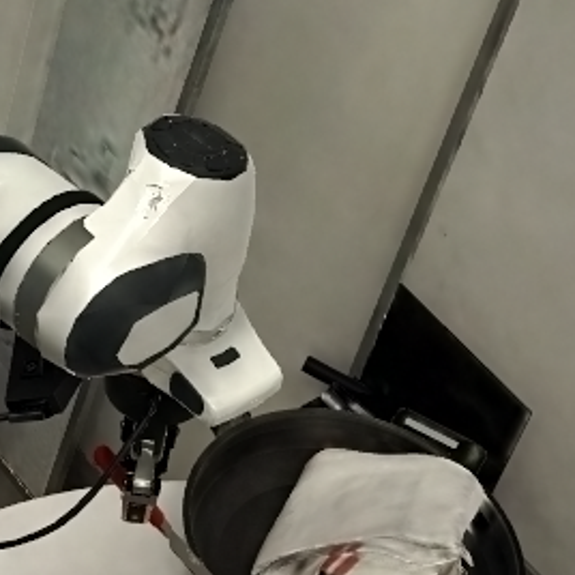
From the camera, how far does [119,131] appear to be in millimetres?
2459

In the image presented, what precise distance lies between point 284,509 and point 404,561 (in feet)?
0.461

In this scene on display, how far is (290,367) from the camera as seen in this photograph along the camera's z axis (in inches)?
93.23

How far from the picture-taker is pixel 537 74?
1.959 m

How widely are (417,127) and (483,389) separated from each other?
0.891 ft

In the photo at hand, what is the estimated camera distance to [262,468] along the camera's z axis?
75.16 inches

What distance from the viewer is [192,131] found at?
4.331 ft

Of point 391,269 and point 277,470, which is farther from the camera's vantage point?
point 391,269

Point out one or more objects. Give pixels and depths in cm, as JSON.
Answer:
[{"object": "white towel", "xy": [413, 522], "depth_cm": 177.6}]

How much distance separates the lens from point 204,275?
1311 mm

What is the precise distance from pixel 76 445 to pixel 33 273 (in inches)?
56.73

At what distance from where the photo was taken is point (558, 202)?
1.980 m

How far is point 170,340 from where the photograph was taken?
1.314 metres

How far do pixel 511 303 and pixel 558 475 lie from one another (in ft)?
0.582

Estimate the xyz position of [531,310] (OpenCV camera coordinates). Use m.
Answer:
(0.237, 0.022, 2.045)

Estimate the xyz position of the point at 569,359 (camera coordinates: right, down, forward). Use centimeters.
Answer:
(27.2, 6.9, 202.3)

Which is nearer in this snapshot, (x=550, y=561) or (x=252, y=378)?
(x=252, y=378)

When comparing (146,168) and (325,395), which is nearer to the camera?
(146,168)
